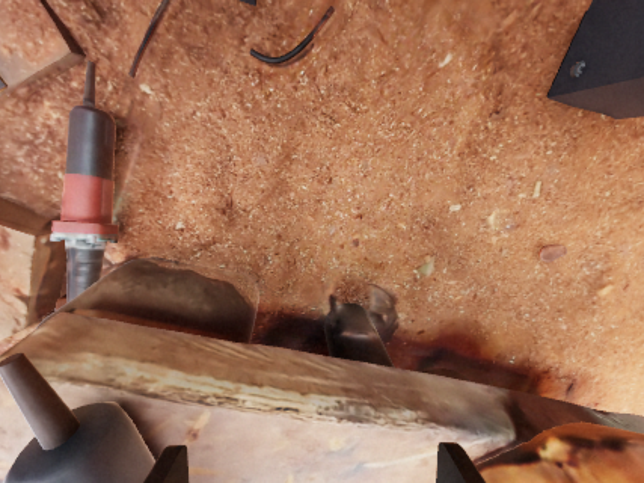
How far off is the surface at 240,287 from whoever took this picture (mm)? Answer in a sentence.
Seen from the camera, the surface at 240,287 lies at a depth of 388 mm.
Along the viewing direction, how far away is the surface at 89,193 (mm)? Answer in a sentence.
The surface at 89,193 has a depth from the camera of 343 mm.
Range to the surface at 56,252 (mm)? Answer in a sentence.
From the viewpoint of this photo, the surface at 56,252 is 387 mm away.
